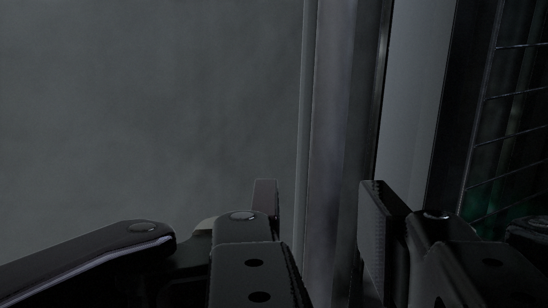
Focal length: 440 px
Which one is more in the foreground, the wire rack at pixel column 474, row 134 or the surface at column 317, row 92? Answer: The surface at column 317, row 92 is closer to the camera.
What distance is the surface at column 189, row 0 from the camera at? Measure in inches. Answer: 8.8 inches from the camera.
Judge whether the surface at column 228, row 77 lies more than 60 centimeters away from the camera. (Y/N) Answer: N
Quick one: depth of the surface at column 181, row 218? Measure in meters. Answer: Its depth is about 0.262 meters.
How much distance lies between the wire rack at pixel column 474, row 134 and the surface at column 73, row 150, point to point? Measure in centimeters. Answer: Straight line: 21.9 centimeters.
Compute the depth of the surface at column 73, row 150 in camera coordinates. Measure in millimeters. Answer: 215 millimeters, roughly.
